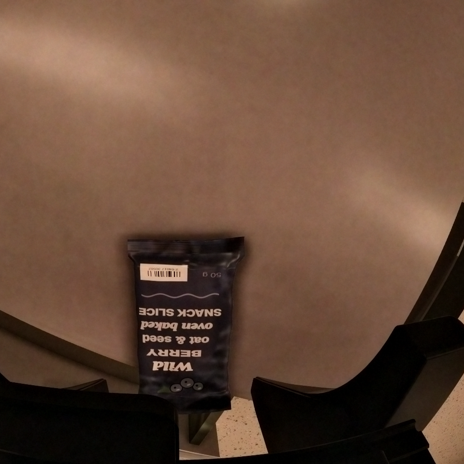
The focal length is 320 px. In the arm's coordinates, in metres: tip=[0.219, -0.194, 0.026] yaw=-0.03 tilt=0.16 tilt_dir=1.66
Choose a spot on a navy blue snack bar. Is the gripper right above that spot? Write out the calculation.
Navy blue snack bar: pixel (177, 340)
Where the gripper would land: (180, 341)
Error right in the image ≈ -0.001 m
Error up in the image ≈ 0.001 m
Image right, in the arm's axes = (cos(yaw), sin(yaw)) = (cos(-0.03), sin(-0.03)) = (1.000, -0.030)
Image up, in the arm's axes = (-sin(yaw), cos(yaw)) = (0.030, 1.000)
Move = error right × image right + error up × image up = -0.001 × (1.000, -0.030) + 0.001 × (0.030, 1.000) = (-0.001, 0.001) m
Target = tip + move = (0.219, -0.194) + (-0.001, 0.001) = (0.218, -0.193) m
Distance to move = √((-0.001)² + 0.001²) = 0.001 m
Lined up (within 0.02 m)? 0.001 < 0.02, so yes
